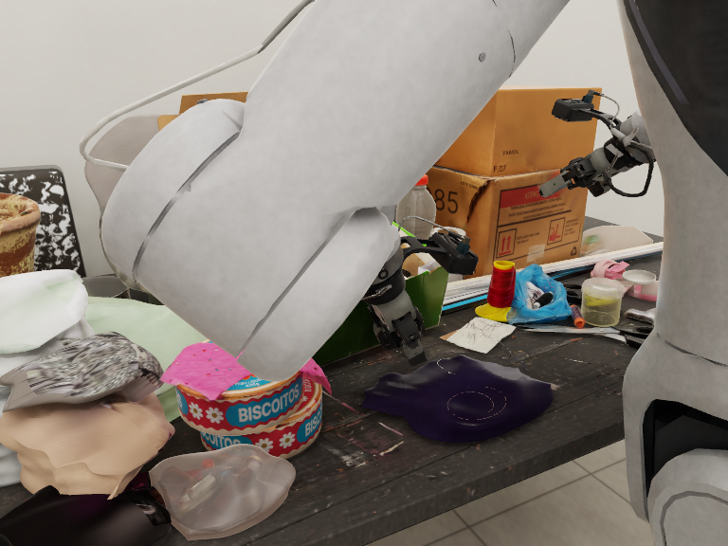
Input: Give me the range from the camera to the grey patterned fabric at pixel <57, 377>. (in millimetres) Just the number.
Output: 541
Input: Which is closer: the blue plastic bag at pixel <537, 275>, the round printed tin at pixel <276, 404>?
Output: round printed tin
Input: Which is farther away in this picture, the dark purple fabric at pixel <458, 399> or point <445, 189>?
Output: point <445, 189>
